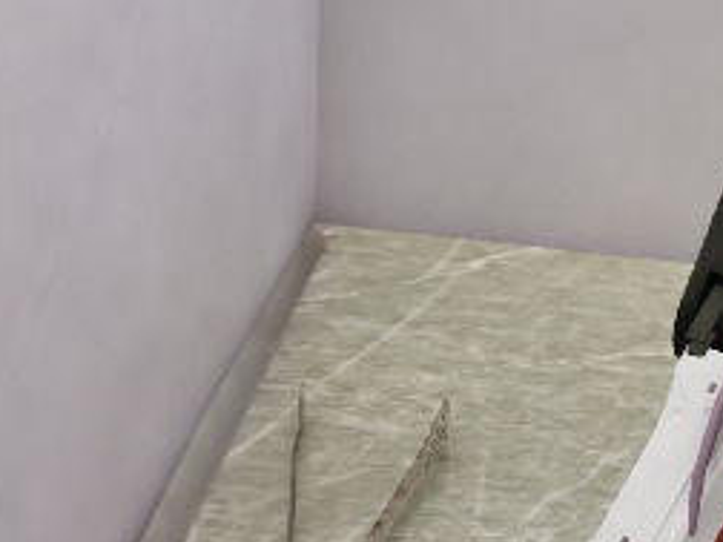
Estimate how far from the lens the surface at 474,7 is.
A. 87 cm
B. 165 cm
B
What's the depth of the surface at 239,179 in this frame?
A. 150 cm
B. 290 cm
A
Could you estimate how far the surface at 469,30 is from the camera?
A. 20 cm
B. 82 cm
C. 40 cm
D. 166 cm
D
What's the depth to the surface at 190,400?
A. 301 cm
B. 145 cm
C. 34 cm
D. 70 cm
B
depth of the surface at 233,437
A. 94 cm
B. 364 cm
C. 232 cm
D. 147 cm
D
